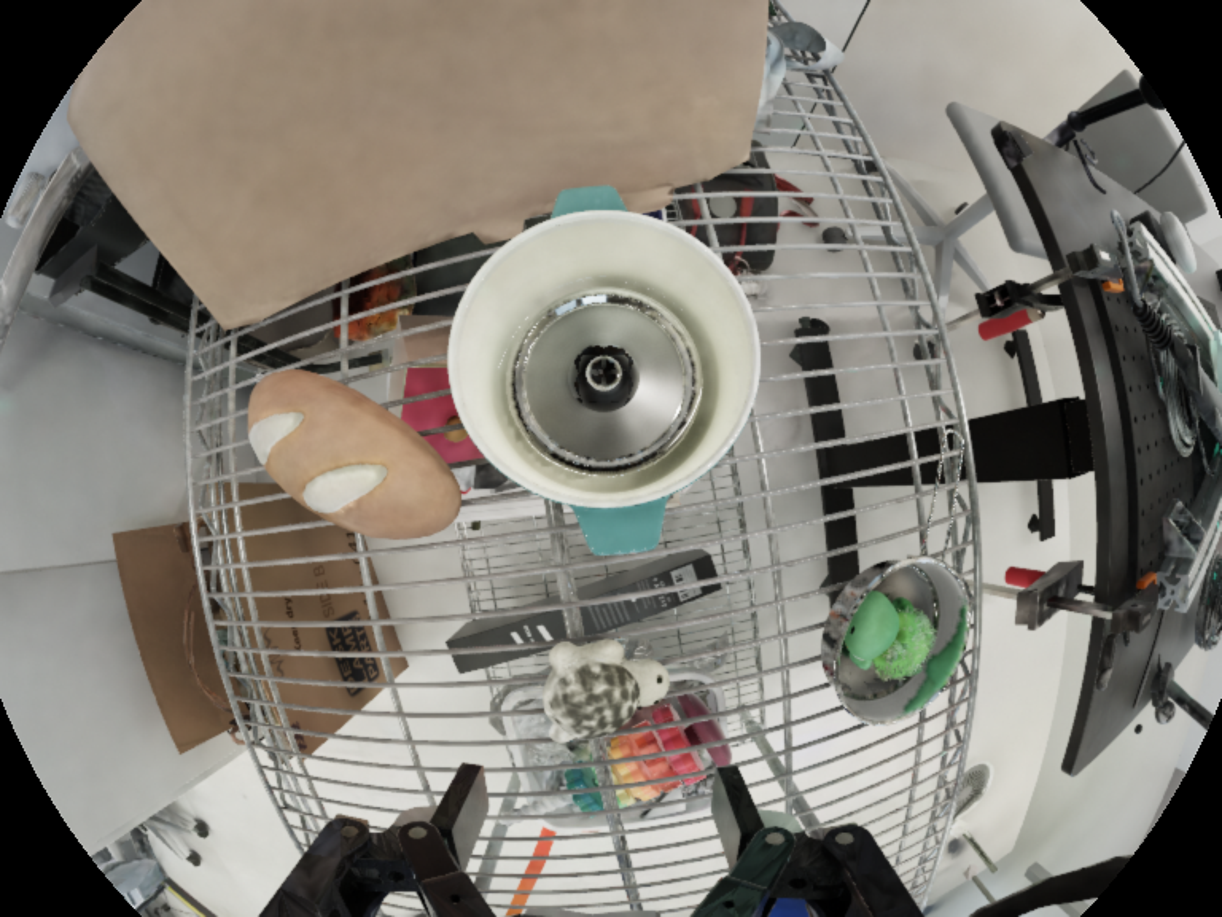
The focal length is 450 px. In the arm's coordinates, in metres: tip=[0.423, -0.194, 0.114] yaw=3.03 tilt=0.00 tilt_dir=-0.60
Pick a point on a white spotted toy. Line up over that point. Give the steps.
White spotted toy: at (584, 701)
Where the gripper would land: (602, 717)
Gap right in the image ~ -0.008 m
Gap up in the image ~ 0.009 m
Image right, in the arm's axes = (cos(yaw), sin(yaw)) = (cos(3.03), sin(3.03)) = (-0.994, 0.111)
Image up, in the arm's axes = (-sin(yaw), cos(yaw)) = (-0.111, -0.994)
Move = gap right * image right + gap up * image up = -0.008 * (-0.994, 0.111) + 0.009 * (-0.111, -0.994) = (0.007, -0.010) m
Target = tip + move = (0.423, -0.194) + (0.007, -0.010) = (0.430, -0.204) m
Distance to move = sqrt(0.007**2 + (-0.010)**2) = 0.012 m
Lined up before moving (within 0.02 m)? 0.012 < 0.02, so yes
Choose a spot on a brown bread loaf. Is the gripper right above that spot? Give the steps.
Brown bread loaf: at (368, 492)
Where the gripper would land: (602, 717)
Gap right in the image ~ -0.100 m
Gap up in the image ~ 0.103 m
Image right, in the arm's axes = (cos(yaw), sin(yaw)) = (cos(3.03), sin(3.03)) = (-0.994, 0.111)
Image up, in the arm's axes = (-sin(yaw), cos(yaw)) = (-0.111, -0.994)
Move = gap right * image right + gap up * image up = -0.100 * (-0.994, 0.111) + 0.103 * (-0.111, -0.994) = (0.088, -0.113) m
Target = tip + move = (0.423, -0.194) + (0.088, -0.113) = (0.511, -0.307) m
Distance to move = sqrt(0.088**2 + (-0.113)**2) = 0.143 m
Lined up (within 0.02 m)? 0.143 >= 0.02, so no
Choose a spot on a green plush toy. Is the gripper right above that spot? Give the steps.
Green plush toy: at (890, 629)
Where the gripper would land: (602, 717)
Gap right in the image ~ 0.145 m
Gap up in the image ~ 0.032 m
Image right, in the arm's axes = (cos(yaw), sin(yaw)) = (cos(3.03), sin(3.03)) = (-0.994, 0.111)
Image up, in the arm's axes = (-sin(yaw), cos(yaw)) = (-0.111, -0.994)
Move = gap right * image right + gap up * image up = 0.145 * (-0.994, 0.111) + 0.032 * (-0.111, -0.994) = (-0.148, -0.016) m
Target = tip + move = (0.423, -0.194) + (-0.148, -0.016) = (0.275, -0.210) m
Distance to move = sqrt((-0.148)**2 + (-0.016)**2) = 0.149 m
Lined up (within 0.02 m)? 0.149 >= 0.02, so no
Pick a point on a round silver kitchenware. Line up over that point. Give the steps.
Round silver kitchenware: at (600, 419)
Where the gripper would land: (602, 717)
Gap right in the image ~ -0.001 m
Gap up in the image ~ 0.140 m
Image right, in the arm's axes = (cos(yaw), sin(yaw)) = (cos(3.03), sin(3.03)) = (-0.994, 0.111)
Image up, in the arm's axes = (-sin(yaw), cos(yaw)) = (-0.111, -0.994)
Move = gap right * image right + gap up * image up = -0.001 * (-0.994, 0.111) + 0.140 * (-0.111, -0.994) = (-0.015, -0.139) m
Target = tip + move = (0.423, -0.194) + (-0.015, -0.139) = (0.408, -0.333) m
Distance to move = sqrt((-0.015)**2 + (-0.139)**2) = 0.140 m
Lined up before moving (within 0.02 m)? 0.140 >= 0.02, so no
